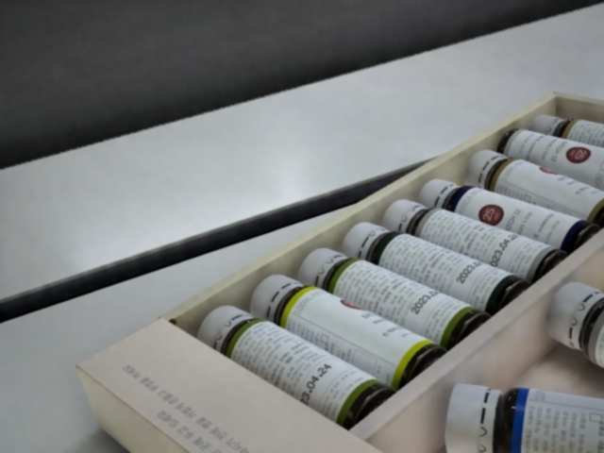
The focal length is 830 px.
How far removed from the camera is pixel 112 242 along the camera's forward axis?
402 millimetres

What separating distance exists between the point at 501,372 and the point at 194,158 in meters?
0.259

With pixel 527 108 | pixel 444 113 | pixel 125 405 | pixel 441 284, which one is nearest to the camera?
pixel 125 405

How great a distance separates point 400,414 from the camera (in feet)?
0.779

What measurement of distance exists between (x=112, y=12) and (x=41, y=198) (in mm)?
139

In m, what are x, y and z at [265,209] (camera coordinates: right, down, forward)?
(-0.018, -0.008, 0.413)

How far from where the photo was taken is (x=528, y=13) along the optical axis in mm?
665

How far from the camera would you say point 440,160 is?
37.4cm

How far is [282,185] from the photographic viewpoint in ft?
1.427

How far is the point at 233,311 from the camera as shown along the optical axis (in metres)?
0.294

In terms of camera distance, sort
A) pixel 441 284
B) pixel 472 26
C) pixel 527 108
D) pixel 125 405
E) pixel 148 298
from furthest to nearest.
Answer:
pixel 472 26, pixel 527 108, pixel 148 298, pixel 441 284, pixel 125 405

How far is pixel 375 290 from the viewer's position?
29.5 cm

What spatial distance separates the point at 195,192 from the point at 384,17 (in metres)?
0.247

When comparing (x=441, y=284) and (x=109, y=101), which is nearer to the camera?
(x=441, y=284)

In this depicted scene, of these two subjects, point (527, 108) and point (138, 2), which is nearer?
point (527, 108)

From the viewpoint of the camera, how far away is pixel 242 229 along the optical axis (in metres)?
0.408

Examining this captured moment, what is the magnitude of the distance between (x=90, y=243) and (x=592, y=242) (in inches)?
9.15

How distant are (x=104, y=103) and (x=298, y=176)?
6.71 inches

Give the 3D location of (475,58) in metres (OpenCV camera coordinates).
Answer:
(0.120, -0.117, 0.575)

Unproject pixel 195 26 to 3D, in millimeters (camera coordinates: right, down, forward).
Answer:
(-70, -132, 548)

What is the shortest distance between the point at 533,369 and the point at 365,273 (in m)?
0.067

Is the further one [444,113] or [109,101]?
[109,101]

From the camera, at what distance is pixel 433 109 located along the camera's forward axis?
1.649ft
